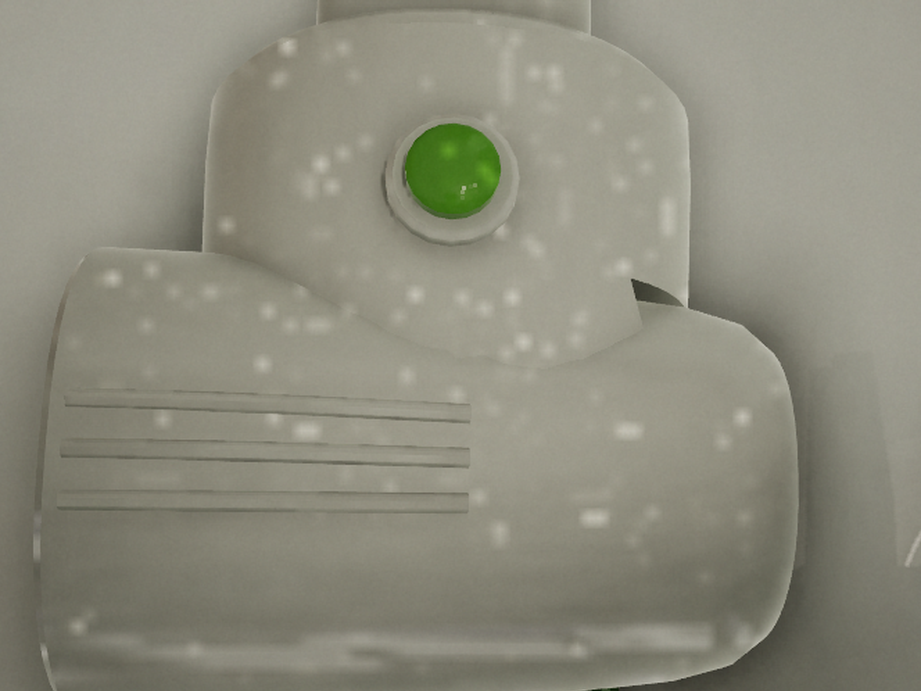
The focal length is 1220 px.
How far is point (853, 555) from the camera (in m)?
0.121
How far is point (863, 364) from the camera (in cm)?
12.3
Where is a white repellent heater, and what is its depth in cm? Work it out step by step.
Position in the image: (353, 437)
Edge pixels: (47, 369), (762, 343)
Span in the image = √((762 - 47)² + (369 - 343)²) = 715 px
True span ≈ 5.1 cm
Distance = focal length × true span / span in the image = 1220 × 5.1 / 715 = 8.7 cm
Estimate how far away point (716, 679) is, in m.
0.121
